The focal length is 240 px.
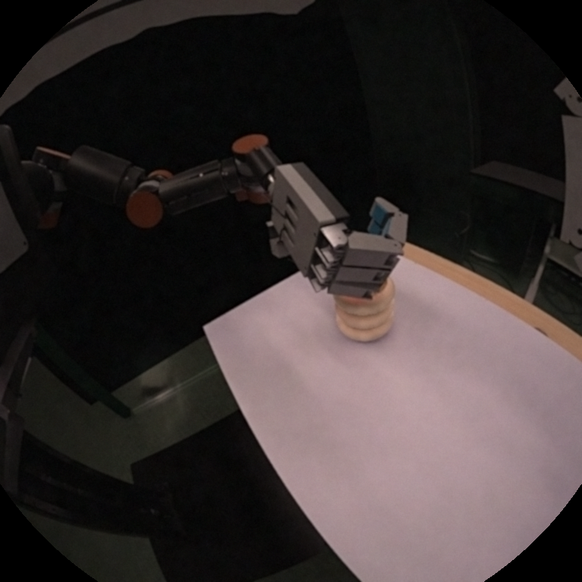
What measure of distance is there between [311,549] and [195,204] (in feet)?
2.715

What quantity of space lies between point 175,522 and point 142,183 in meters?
0.865

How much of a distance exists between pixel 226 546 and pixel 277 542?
0.476 ft

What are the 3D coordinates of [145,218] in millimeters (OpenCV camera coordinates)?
(-304, -152, 425)

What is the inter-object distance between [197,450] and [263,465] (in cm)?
23.0

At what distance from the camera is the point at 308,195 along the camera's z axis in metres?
0.243

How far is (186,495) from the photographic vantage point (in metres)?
0.474

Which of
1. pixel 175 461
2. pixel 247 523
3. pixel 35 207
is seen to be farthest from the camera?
pixel 175 461

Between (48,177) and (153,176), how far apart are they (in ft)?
0.806

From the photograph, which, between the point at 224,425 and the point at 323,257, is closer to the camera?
the point at 323,257

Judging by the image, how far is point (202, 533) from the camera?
1.245 feet

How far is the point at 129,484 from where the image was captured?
34.8cm

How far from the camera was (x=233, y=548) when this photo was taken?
35.2cm

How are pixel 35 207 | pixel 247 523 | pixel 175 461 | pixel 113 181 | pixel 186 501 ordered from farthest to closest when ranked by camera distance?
pixel 175 461, pixel 186 501, pixel 247 523, pixel 113 181, pixel 35 207

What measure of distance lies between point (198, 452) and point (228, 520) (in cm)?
24.8

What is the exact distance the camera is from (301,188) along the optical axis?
249 millimetres

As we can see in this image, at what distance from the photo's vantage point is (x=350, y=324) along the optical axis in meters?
0.382

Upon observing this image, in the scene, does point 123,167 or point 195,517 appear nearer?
point 123,167

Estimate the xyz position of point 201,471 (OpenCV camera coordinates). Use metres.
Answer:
(-0.269, 0.547, 0.549)

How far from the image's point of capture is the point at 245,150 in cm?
36.2

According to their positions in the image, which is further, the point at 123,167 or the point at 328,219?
the point at 123,167

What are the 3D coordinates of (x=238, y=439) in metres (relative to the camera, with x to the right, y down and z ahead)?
(-0.160, 0.451, 0.625)

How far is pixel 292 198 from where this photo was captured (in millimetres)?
259
